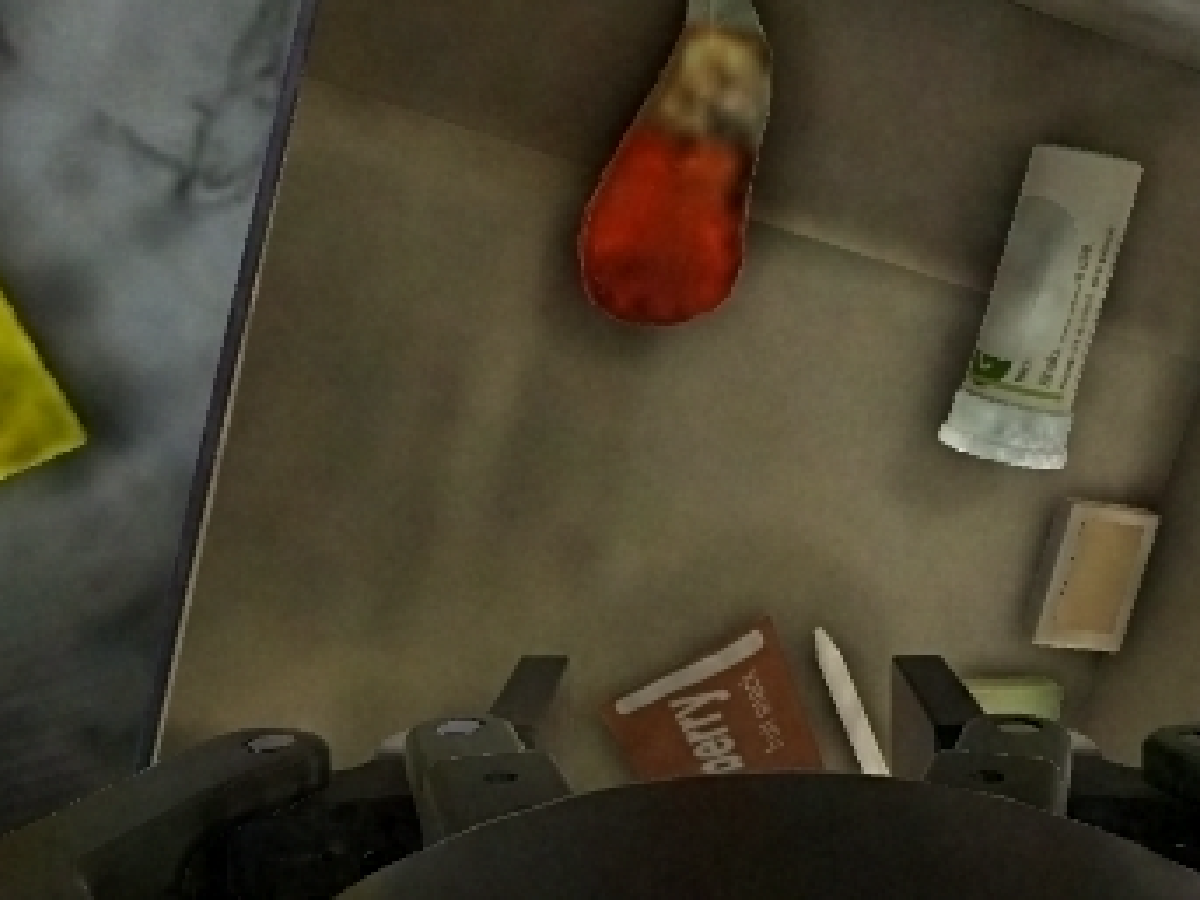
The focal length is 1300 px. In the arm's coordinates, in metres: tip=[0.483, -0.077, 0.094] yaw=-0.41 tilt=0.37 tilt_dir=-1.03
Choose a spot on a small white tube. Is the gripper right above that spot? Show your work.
Small white tube: at (1030, 337)
Going straight down, the gripper lands at: (541, 435)
Offset right in the picture ≈ 0.122 m
Offset up in the picture ≈ 0.023 m
Picture right, in the arm's axes = (cos(yaw), sin(yaw)) = (cos(-0.41), sin(-0.41)) = (0.917, -0.399)
Picture up, in the arm's axes = (-sin(yaw), cos(yaw)) = (0.399, 0.917)
Move = offset right × picture right + offset up × picture up = 0.122 × (0.917, -0.399) + 0.023 × (0.399, 0.917) = (0.121, -0.028) m
Target = tip + move = (0.483, -0.077) + (0.121, -0.028) = (0.604, -0.105) m
Distance to move = √(0.121² + (-0.028)²) = 0.124 m
Lined up (within 0.02 m)? 0.124 ≥ 0.02, so no
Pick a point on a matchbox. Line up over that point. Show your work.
Matchbox: at (1107, 586)
Going straight down, the gripper lands at: (541, 435)
Offset right in the picture ≈ 0.165 m
Offset up in the picture ≈ -0.059 m
Picture right, in the arm's axes = (cos(yaw), sin(yaw)) = (cos(-0.41), sin(-0.41)) = (0.917, -0.399)
Picture up, in the arm's axes = (-sin(yaw), cos(yaw)) = (0.399, 0.917)
Move = offset right × picture right + offset up × picture up = 0.165 × (0.917, -0.399) + (-0.059) × (0.399, 0.917) = (0.128, -0.120) m
Target = tip + move = (0.483, -0.077) + (0.128, -0.120) = (0.611, -0.197) m
Distance to move = √(0.128² + (-0.120)²) = 0.175 m
Lined up to begin with (within 0.02 m)? 0.175 ≥ 0.02, so no
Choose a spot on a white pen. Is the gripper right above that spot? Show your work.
White pen: at (855, 712)
Going straight down, the gripper lands at: (541, 435)
Offset right in the picture ≈ 0.086 m
Offset up in the picture ≈ -0.087 m
Picture right, in the arm's axes = (cos(yaw), sin(yaw)) = (cos(-0.41), sin(-0.41)) = (0.917, -0.399)
Picture up, in the arm's axes = (-sin(yaw), cos(yaw)) = (0.399, 0.917)
Move = offset right × picture right + offset up × picture up = 0.086 × (0.917, -0.399) + (-0.087) × (0.399, 0.917) = (0.044, -0.114) m
Target = tip + move = (0.483, -0.077) + (0.044, -0.114) = (0.527, -0.191) m
Distance to move = √(0.044² + (-0.114)²) = 0.122 m
Lined up (within 0.02 m)? 0.122 ≥ 0.02, so no
